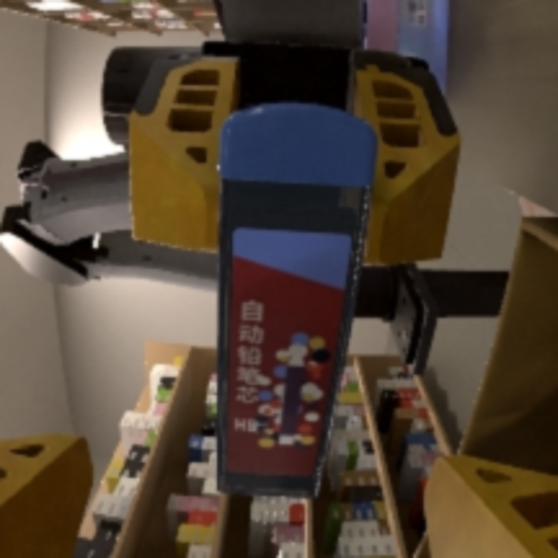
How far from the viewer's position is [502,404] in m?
0.340

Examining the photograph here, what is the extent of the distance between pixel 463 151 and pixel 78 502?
0.386 m

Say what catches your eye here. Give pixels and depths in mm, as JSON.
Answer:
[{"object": "blue capped pack", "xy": [303, 264], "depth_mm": 103}]

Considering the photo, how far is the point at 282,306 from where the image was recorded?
10.8cm

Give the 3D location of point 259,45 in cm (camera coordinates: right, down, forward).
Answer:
(-0.6, -7.8, 15.1)

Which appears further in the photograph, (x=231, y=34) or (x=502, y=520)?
(x=231, y=34)

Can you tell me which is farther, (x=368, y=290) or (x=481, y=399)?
(x=368, y=290)

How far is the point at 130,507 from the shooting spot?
169.9 centimetres

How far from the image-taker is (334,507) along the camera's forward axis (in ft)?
6.104

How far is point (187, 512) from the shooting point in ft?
5.926

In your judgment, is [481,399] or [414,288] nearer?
[481,399]

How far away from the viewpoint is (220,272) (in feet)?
0.343

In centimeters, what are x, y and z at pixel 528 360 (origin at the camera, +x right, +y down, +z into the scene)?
(17.9, 6.5, 32.5)

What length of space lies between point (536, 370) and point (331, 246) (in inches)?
11.79

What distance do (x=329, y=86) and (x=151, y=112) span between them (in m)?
0.070

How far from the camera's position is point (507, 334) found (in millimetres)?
316

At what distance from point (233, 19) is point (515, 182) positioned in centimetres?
21.8

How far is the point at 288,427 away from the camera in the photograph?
12.6 centimetres
